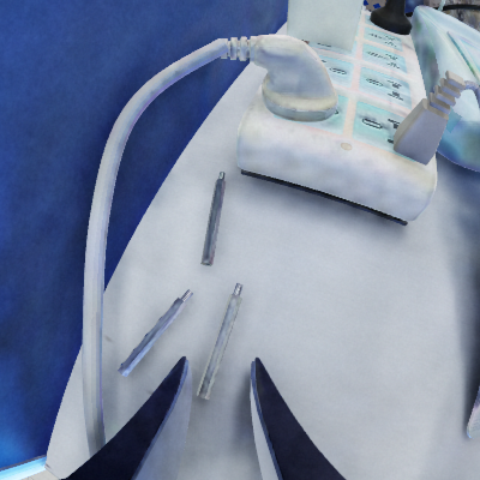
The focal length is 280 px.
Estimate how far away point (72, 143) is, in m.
0.074
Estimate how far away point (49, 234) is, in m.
0.079
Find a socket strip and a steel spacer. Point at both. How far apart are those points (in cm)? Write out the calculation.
Socket strip: pixel (382, 143), depth ≈ 10.5 cm
Steel spacer: pixel (214, 369), depth ≈ 10.5 cm
Offset in the image plane ≈ 11.9 cm
Depth offset = 10.5 − 10.5 = 0.0 cm
Distance = √(offset in the image plane² + depth offset²) = √(11.9² + 0.0²) = 11.9 cm
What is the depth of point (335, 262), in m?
0.123
